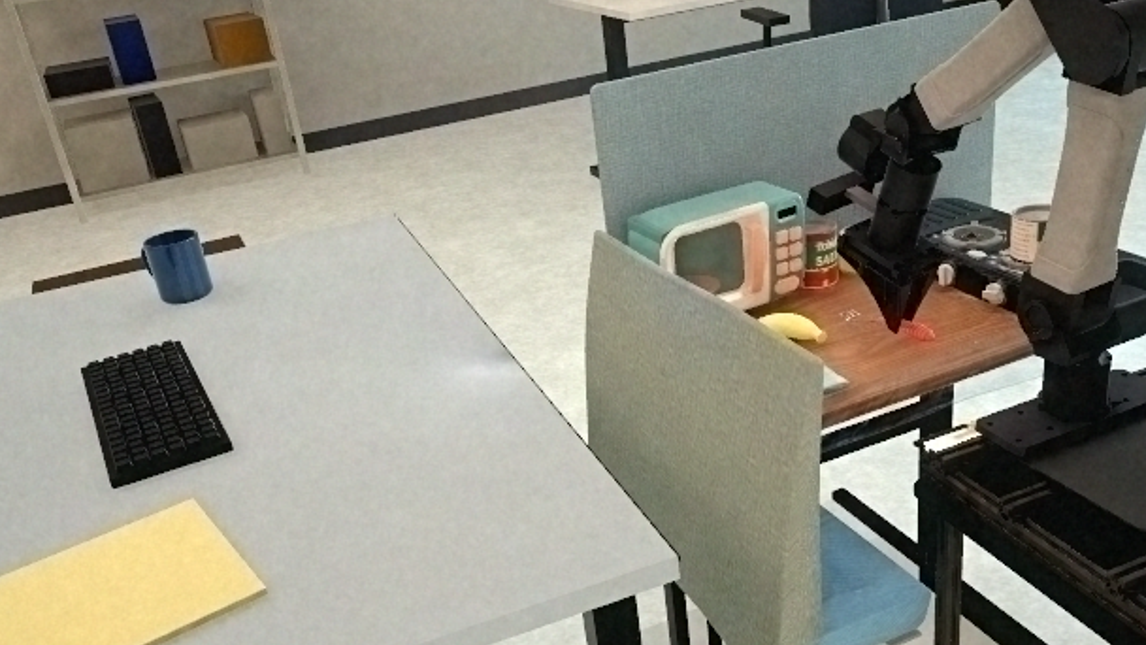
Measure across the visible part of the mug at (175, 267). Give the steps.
Real size ~ 8.4 cm
Edges: (150, 276), (205, 258)
Size in the image = sqrt((205 - 150)**2 + (276 - 258)**2) = 58 px
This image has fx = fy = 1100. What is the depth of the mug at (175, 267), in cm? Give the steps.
Depth = focal length * real size / size in the image = 1100 * 8.4 / 58 = 159.3 cm
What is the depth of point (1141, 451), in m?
1.050
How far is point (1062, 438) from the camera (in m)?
1.072
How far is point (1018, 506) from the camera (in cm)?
102.8
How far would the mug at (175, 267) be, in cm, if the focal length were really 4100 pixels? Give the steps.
Depth = focal length * real size / size in the image = 4100 * 8.4 / 58 = 593.8 cm
